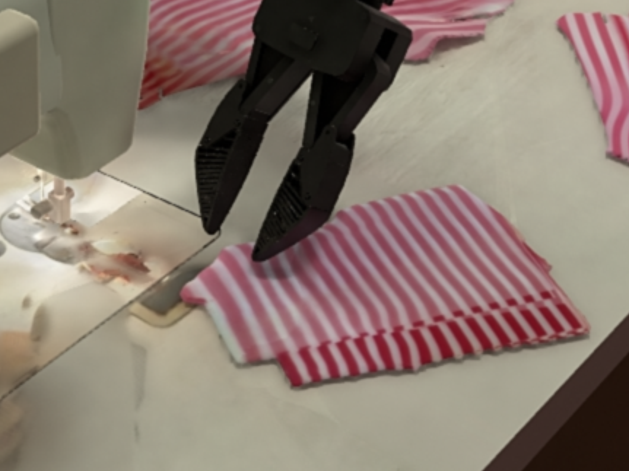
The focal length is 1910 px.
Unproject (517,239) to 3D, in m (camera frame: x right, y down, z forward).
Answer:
(0.132, 0.003, 1.244)

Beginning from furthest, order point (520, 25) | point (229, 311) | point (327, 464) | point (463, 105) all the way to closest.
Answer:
point (520, 25) > point (463, 105) > point (229, 311) > point (327, 464)

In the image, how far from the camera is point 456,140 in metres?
1.349

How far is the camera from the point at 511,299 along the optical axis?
3.899 feet

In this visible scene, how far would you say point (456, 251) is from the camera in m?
1.228

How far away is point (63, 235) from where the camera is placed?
3.998ft

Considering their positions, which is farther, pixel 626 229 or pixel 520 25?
pixel 520 25

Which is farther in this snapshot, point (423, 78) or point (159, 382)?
point (423, 78)

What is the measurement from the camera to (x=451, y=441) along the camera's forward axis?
1079 mm

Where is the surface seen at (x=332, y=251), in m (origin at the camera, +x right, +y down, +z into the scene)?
(0.011, 0.010, 1.218)

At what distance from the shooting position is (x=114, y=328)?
1.143m

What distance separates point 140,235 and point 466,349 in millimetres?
228

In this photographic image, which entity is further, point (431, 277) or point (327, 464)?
point (431, 277)

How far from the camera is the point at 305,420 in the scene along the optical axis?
108.5 cm

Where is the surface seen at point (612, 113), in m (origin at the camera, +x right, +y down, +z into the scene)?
(0.217, -0.089, 1.388)

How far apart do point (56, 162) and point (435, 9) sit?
1.486 feet

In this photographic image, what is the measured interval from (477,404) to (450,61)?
0.406m

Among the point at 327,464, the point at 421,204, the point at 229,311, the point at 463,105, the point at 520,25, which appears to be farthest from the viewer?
the point at 520,25

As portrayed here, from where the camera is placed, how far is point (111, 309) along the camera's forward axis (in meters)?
1.158

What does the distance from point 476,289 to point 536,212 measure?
0.110 metres

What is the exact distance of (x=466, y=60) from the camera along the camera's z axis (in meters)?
1.447

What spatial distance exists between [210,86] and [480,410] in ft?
1.286

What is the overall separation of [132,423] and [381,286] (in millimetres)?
200
